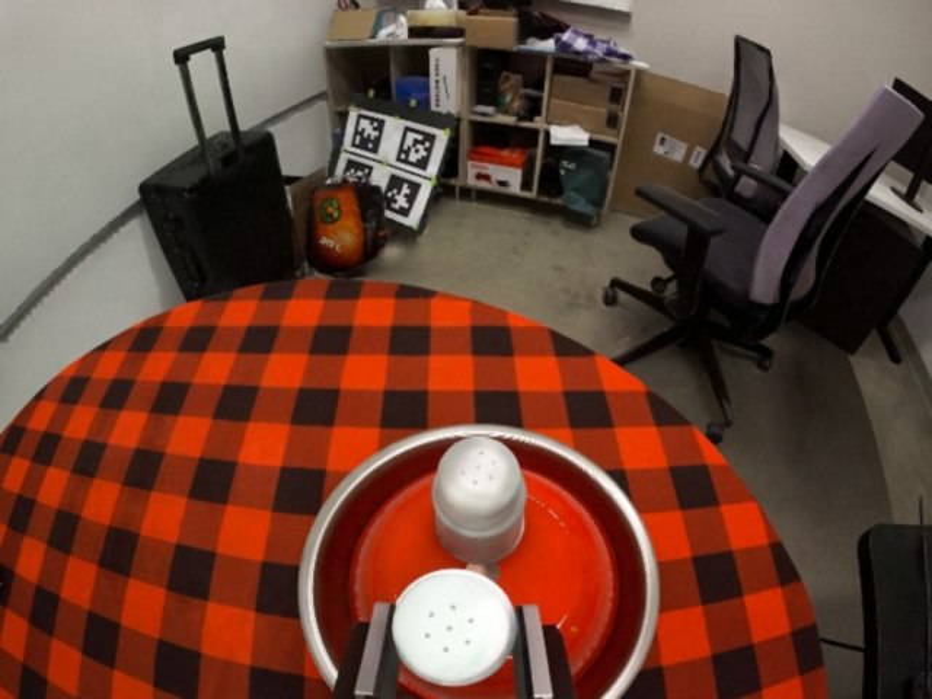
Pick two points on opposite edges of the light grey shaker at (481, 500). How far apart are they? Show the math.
True size ~ 3.5 cm
Endpoints: (432, 500), (525, 500)
Apparent size = 525 - 432 = 93 px
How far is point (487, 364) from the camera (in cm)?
39.9
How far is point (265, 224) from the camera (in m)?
1.34
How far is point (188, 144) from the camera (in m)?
1.15
